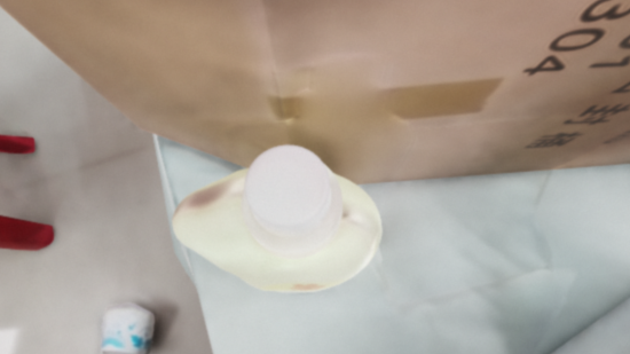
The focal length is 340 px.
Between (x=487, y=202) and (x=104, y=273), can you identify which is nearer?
(x=487, y=202)

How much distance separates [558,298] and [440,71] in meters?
0.364

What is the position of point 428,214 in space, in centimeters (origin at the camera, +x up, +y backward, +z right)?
(-4.9, -44.0, 14.8)

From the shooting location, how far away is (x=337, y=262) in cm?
23.1

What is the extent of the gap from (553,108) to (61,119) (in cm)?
122.6

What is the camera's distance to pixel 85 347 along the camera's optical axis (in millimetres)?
864

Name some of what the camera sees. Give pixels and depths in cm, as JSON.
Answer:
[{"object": "red stool", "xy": [29, 238], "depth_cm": 88.9}]

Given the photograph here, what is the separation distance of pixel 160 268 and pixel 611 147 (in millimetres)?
954

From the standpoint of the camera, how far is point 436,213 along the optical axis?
440 millimetres

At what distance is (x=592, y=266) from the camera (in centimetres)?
41.8

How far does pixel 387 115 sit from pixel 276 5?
0.135 metres

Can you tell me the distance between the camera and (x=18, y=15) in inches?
10.57

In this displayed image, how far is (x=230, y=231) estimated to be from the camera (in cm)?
22.6

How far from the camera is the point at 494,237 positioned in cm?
43.0

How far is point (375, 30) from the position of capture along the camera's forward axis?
170 millimetres

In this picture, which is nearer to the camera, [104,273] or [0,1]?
[0,1]

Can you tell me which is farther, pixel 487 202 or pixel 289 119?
pixel 487 202

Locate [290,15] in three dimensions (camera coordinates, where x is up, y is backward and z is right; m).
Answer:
(0.074, -0.157, -0.011)
